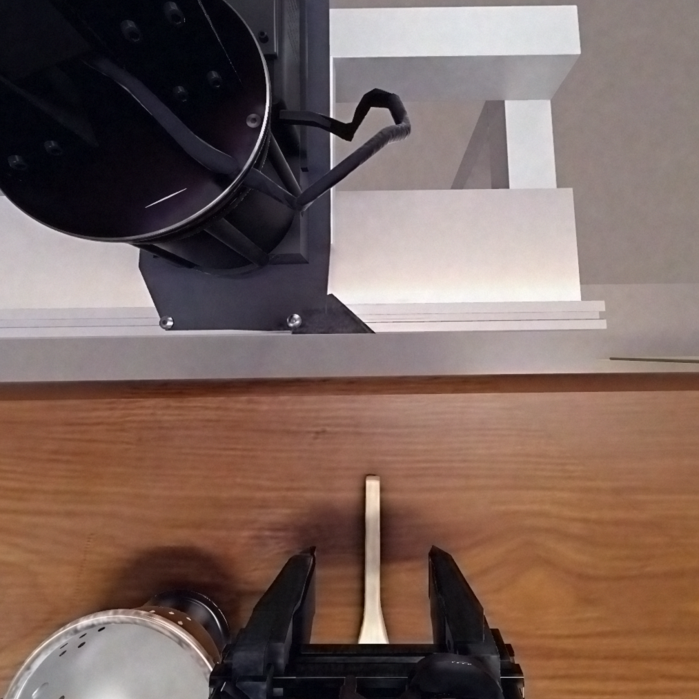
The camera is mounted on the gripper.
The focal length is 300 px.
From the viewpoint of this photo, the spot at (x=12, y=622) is 20.4 cm away.
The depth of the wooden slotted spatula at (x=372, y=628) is 16.9 cm.
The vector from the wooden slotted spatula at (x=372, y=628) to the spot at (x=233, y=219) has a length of 21.4 cm.
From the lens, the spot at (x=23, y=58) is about 8.1 cm away.
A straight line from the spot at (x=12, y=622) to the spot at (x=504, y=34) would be 47.5 cm long.
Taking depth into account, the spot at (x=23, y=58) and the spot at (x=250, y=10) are 11.5 cm apart.
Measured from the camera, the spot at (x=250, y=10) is 13.8 cm away.
